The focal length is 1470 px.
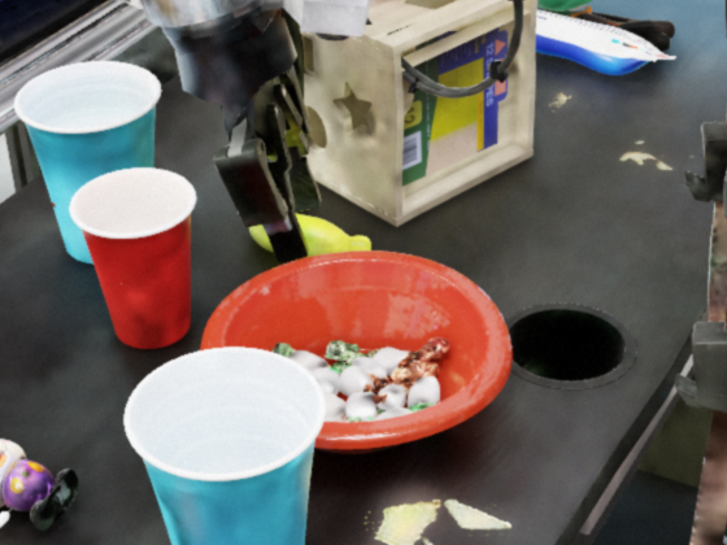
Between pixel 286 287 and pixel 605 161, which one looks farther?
pixel 605 161

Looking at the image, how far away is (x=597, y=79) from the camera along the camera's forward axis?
1207mm

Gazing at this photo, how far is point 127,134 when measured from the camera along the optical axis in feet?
3.097

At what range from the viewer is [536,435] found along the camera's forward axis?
85.3cm

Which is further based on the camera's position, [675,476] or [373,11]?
[675,476]

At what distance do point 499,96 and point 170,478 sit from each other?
0.496 meters

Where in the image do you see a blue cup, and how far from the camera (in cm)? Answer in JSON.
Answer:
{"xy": [220, 475], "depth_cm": 65.8}

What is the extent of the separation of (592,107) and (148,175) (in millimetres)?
409

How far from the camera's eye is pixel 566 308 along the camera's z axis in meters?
0.952

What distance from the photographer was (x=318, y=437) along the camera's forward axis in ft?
2.560

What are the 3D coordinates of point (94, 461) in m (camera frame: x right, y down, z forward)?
(-0.156, 0.109, 0.843)

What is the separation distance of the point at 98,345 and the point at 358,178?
0.754ft

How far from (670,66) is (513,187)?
0.757ft

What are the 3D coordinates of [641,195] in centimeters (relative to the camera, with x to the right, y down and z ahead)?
(19.9, -5.5, 106.1)

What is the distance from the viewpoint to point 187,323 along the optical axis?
93.4 centimetres

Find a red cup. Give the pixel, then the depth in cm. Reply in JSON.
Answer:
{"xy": [125, 251], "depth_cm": 86.8}

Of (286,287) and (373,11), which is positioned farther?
(373,11)

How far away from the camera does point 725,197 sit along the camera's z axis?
651 mm

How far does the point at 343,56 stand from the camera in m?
1.000
